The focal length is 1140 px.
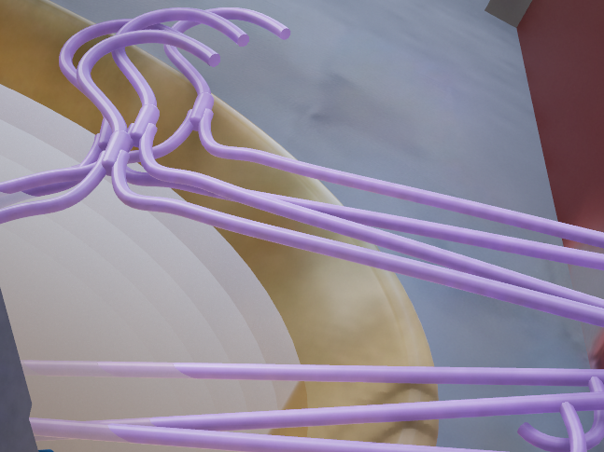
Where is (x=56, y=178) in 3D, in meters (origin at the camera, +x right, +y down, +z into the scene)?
(-0.093, -0.018, 0.432)

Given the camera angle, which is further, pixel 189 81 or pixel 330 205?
pixel 189 81

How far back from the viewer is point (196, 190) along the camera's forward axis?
0.429m

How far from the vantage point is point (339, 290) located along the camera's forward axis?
1.430ft

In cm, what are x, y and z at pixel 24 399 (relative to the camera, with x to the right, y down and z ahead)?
(-6.1, 3.8, 24.9)

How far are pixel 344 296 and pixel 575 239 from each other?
0.289ft

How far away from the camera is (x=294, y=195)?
0.476m

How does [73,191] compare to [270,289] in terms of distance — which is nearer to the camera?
[73,191]

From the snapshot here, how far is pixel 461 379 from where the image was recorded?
0.362 meters

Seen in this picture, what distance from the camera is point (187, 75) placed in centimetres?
51.5

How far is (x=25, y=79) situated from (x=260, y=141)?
0.376 ft

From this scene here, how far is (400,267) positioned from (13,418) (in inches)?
5.92

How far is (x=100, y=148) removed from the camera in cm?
45.2

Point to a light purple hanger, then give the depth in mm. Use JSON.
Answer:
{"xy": [115, 166], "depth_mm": 417}

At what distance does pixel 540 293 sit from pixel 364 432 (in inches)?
2.78

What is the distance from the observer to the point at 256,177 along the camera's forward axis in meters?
0.488

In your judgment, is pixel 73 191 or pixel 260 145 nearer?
pixel 73 191

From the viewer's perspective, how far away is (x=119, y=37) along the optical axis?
483 mm
